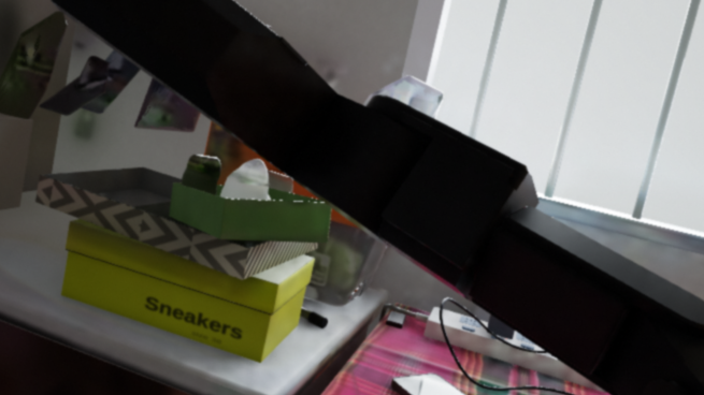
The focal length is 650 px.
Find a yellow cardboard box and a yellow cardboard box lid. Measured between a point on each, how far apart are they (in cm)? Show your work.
Yellow cardboard box: at (144, 305), depth ~ 81.0 cm
Yellow cardboard box lid: at (260, 292), depth ~ 76.3 cm
Offset in the image plane ~ 15.3 cm
Depth offset = 81.0 - 76.3 = 4.7 cm
Total distance = sqrt(offset in the image plane**2 + depth offset**2) = sqrt(15.3**2 + 4.7**2) = 16.0 cm
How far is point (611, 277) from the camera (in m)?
0.429
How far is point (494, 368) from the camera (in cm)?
90.8
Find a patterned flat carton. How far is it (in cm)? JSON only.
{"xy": [82, 191], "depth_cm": 84.5}
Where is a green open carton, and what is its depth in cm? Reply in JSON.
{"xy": [273, 227], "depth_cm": 74.7}
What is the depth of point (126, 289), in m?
0.816
